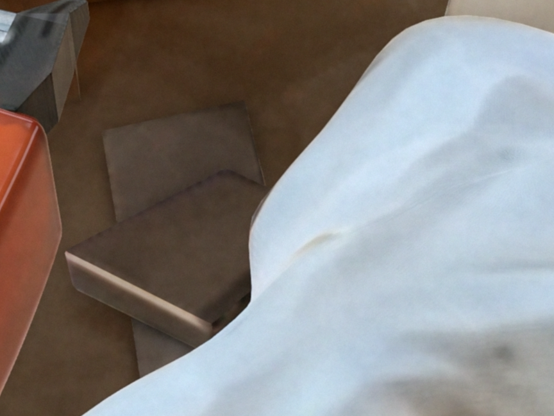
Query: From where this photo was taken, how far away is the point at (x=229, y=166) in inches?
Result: 37.4
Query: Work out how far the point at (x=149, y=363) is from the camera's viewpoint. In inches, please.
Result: 35.0
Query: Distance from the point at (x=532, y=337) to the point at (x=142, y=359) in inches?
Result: 17.3
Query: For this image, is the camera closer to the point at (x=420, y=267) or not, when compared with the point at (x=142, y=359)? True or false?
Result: true
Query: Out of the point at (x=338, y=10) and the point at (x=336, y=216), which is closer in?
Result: point at (x=336, y=216)
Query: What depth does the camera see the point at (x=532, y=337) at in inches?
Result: 18.2
